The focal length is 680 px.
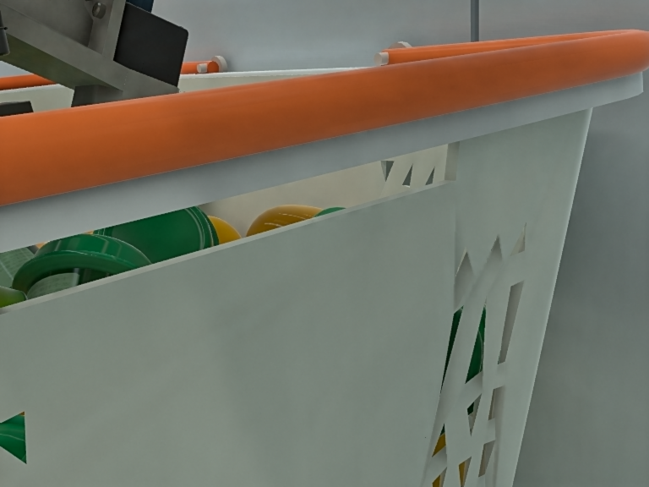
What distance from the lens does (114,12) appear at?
0.796 feet

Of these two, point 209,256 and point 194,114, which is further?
point 209,256

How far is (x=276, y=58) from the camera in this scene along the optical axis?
1.425 ft

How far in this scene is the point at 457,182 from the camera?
18.1 cm

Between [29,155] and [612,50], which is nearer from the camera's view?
[29,155]

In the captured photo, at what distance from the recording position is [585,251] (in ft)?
0.963

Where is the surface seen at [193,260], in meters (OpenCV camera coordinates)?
(-0.026, 0.003, 0.135)

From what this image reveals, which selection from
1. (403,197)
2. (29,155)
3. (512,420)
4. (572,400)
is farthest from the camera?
(572,400)

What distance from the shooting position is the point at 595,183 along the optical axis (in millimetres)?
283

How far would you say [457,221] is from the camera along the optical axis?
0.188 m

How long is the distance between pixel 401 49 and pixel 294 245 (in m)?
0.204

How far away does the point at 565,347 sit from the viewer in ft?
1.023

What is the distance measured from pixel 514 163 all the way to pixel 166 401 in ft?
0.386

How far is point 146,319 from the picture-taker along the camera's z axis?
0.439 ft

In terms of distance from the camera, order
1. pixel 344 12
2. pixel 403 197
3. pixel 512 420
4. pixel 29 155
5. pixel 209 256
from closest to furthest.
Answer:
pixel 29 155 → pixel 209 256 → pixel 403 197 → pixel 512 420 → pixel 344 12

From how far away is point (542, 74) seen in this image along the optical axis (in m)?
0.165

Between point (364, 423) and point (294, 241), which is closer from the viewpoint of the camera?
point (294, 241)

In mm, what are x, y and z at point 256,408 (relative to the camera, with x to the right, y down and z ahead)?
(-16, 39, 161)

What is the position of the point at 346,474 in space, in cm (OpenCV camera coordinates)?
(0.6, 6.5, 19.2)

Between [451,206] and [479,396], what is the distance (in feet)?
0.261

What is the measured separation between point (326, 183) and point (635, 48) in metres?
0.201

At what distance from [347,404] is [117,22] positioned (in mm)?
159

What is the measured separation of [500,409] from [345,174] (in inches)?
6.29
